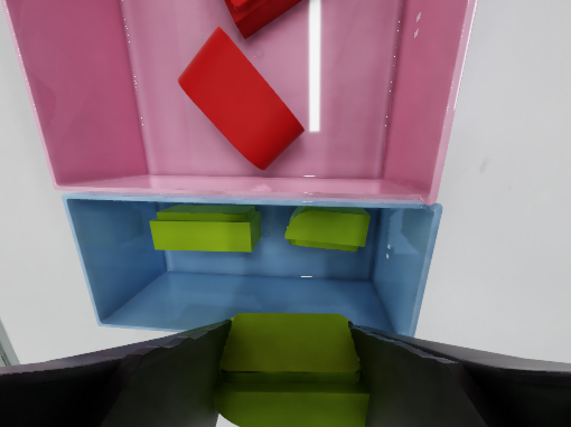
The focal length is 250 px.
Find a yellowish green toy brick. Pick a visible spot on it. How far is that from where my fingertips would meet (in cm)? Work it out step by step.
Where the fingertips would meet: at (289, 321), depth ≈ 9.4 cm
Yellowish green toy brick: at (289, 391), depth ≈ 7.1 cm
Forward = object depth - fingertip depth = 7.1 - 9.4 = -2.3 cm
Right of the fingertips ≈ 0.0 cm
Down from the fingertips ≈ 1.4 cm
Distance = √(forward² + right² + down²) = √((-2.3)² + 0.0² + 1.4²) = 2.7 cm
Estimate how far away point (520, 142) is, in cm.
15.4
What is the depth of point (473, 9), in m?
0.077
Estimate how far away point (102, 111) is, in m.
0.136
